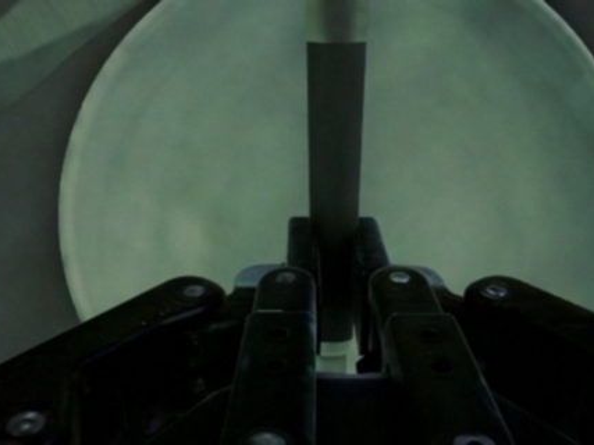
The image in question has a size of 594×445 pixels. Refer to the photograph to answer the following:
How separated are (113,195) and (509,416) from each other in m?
0.17

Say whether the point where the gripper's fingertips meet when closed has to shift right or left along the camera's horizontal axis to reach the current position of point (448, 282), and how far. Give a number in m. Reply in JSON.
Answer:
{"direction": "right", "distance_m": 0.048}

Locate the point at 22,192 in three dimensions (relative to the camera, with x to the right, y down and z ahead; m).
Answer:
(-0.104, -0.011, 0.245)

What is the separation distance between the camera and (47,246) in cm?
25.1

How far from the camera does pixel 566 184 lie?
8.90 inches

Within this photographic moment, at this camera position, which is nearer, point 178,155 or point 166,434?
point 166,434

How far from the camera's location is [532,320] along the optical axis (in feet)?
0.39

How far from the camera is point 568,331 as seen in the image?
11.3cm

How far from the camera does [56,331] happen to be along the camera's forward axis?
262 mm

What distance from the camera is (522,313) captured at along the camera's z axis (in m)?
0.12

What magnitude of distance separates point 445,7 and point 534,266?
99mm

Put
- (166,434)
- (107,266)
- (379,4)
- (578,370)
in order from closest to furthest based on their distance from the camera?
(166,434), (578,370), (379,4), (107,266)

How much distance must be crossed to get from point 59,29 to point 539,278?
19.5cm

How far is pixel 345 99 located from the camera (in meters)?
0.15

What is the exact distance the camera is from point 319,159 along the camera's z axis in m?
0.16

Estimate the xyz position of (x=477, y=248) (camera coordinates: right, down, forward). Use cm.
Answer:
(6.7, 1.0, 24.0)

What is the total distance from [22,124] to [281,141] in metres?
0.10

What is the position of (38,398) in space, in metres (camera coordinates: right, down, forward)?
(-0.038, 0.026, 0.096)

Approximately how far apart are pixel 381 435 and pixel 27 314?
0.21 metres

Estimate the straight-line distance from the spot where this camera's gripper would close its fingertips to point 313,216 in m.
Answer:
0.02

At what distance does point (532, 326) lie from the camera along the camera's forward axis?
119 mm

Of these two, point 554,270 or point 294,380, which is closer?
point 294,380

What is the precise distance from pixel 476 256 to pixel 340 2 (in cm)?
12.7

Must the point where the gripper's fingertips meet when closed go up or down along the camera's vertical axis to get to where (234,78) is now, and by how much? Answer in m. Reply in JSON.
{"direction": "up", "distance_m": 0.057}

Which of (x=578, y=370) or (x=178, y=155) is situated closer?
(x=578, y=370)

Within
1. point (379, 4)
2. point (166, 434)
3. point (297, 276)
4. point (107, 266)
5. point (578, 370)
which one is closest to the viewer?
point (166, 434)

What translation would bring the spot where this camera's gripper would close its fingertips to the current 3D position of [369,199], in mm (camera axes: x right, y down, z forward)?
(16, -16, 52)
